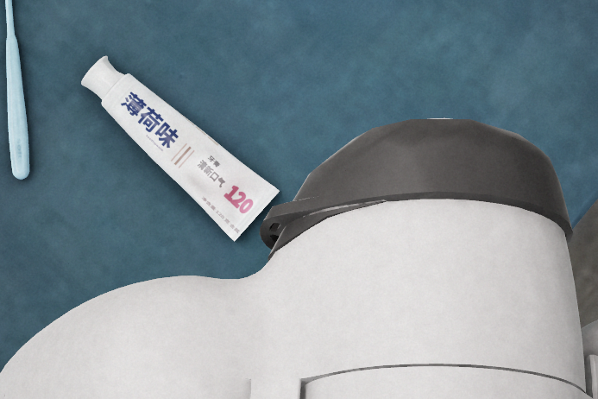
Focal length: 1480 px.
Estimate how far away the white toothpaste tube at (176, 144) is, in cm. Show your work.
Physical size ≈ 15.7 cm
Edge pixels: (112, 86), (257, 216)
Size in the image = √((257 - 112)² + (216 - 86)²) = 195 px
Distance = focal length · physical size / size in the image = 1480 · 15.7 / 195 = 119.2 cm
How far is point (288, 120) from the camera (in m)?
1.23
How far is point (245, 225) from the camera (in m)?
1.20
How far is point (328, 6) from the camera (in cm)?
125.3
